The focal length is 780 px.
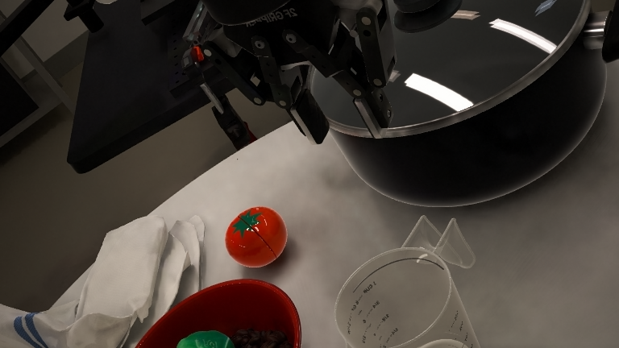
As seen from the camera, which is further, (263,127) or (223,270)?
(263,127)

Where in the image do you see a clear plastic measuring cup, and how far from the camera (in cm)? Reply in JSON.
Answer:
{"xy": [425, 295], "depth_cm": 55.2}

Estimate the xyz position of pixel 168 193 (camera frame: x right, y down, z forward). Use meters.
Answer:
(-0.431, 0.061, 2.392)

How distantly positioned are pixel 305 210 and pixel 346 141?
13.7cm

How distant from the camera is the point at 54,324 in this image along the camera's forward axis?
2.312 ft

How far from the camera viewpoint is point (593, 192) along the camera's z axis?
0.603 m

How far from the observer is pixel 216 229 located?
80.0 cm

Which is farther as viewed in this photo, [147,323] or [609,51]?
[147,323]

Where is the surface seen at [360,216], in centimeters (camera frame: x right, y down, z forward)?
(4.7, 3.9, 71.0)

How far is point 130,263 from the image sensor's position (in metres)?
0.776

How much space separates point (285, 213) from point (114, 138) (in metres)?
0.298

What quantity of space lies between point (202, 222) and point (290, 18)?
38.4cm

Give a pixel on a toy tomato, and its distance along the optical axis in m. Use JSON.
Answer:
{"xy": [248, 242], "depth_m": 0.692}

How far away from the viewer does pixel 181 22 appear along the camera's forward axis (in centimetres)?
110.3

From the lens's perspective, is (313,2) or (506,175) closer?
(313,2)

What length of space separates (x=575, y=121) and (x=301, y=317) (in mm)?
271

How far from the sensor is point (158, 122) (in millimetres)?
947

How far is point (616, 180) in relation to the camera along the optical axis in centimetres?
60.0

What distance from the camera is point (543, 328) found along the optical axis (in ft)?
1.760
